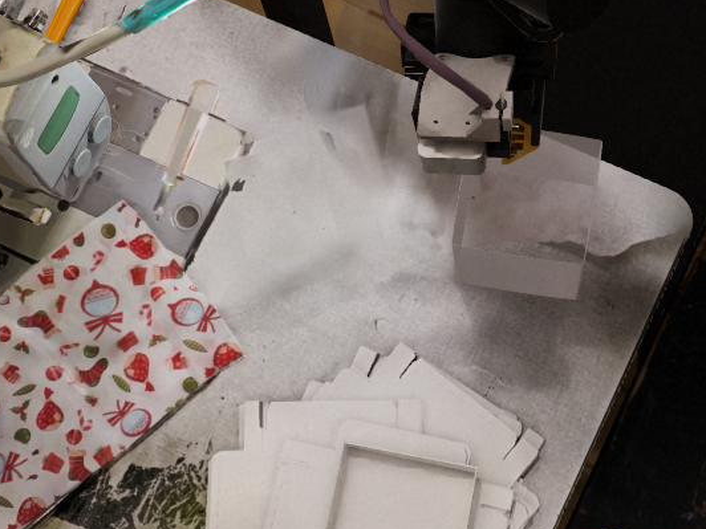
In camera coordinates, point 692,159 has a depth of 51.9 inches.
Of the two, point 589,19 and point 59,265, the farther is point 59,265.
The range from the camera to point 328,410 is 40.8 inches.
The z-distance from the camera to point 386,509 is 39.7 inches.
Looking through the camera, the flat white cardboard located at 256,472 is about 40.5 inches away.
Going straight from the flat white cardboard located at 256,472 to the translucent packaging located at 538,276 covers 10.2 inches.
